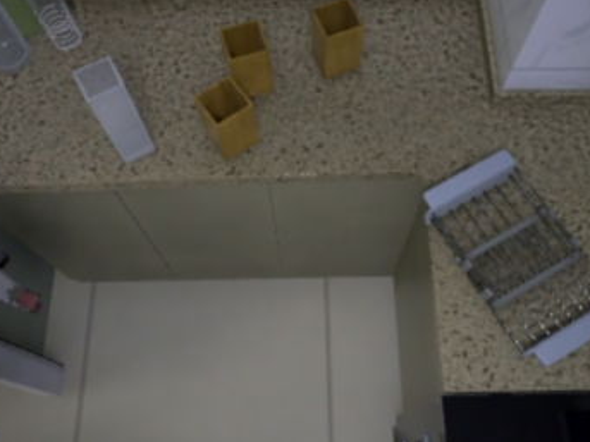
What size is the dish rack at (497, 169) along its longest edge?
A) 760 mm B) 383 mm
B)
